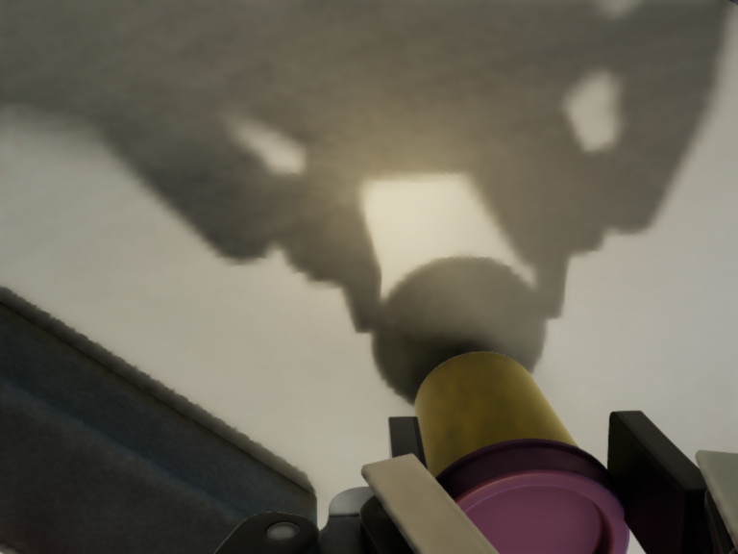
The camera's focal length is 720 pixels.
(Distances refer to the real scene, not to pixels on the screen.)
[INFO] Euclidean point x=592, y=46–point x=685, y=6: 23 mm.
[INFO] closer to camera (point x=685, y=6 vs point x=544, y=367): Point x=685, y=6.
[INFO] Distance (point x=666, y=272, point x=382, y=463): 121 mm.
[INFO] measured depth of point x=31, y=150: 174 mm.
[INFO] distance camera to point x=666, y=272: 202 mm.
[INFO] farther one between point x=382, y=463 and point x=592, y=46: Point x=592, y=46.
